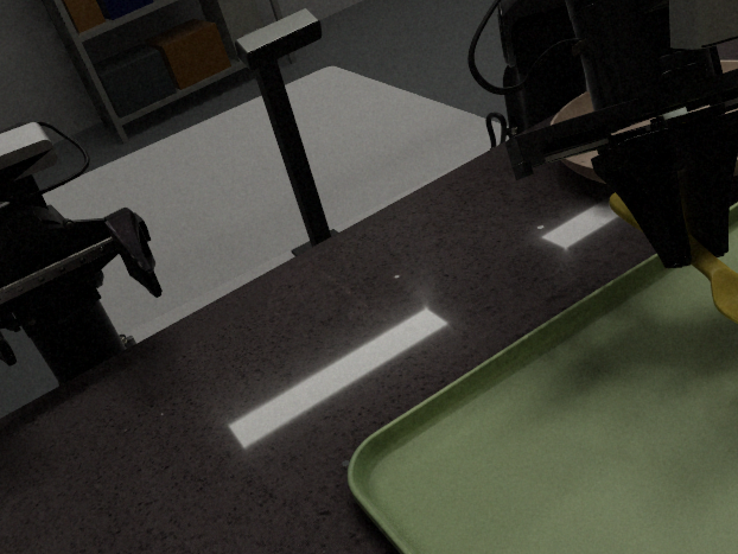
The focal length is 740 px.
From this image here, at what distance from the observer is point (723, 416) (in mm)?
390

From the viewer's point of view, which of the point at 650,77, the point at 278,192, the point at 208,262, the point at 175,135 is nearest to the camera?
the point at 650,77

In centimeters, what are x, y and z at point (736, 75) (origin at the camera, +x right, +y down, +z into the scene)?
(18.5, -10.1, 39.6)

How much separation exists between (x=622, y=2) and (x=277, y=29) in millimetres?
382

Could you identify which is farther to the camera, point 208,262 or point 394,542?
point 208,262

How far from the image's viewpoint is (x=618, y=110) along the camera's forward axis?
390 mm

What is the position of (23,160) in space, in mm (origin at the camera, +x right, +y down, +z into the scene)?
(-248, -83, 525)

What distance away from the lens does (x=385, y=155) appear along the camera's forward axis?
103.0cm

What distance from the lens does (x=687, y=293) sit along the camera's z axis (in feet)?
1.56

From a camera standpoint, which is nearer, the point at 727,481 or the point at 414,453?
the point at 727,481

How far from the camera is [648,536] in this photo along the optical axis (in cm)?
34.2

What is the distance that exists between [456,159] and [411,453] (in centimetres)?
60.7

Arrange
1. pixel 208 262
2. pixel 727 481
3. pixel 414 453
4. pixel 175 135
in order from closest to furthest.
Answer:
pixel 727 481 < pixel 414 453 < pixel 208 262 < pixel 175 135

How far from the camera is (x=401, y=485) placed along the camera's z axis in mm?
404

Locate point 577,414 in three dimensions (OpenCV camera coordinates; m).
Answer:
(0.116, 0.077, 0.416)

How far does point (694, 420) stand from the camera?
39.2 cm

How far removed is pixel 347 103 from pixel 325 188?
292 millimetres

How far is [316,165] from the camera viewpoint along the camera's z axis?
1.06m

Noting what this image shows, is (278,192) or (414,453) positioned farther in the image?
(278,192)

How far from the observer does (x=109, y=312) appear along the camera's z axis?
2.810 feet

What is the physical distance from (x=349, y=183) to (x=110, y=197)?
0.41 meters

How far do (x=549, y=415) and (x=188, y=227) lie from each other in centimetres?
68.8

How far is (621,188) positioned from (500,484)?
0.18m
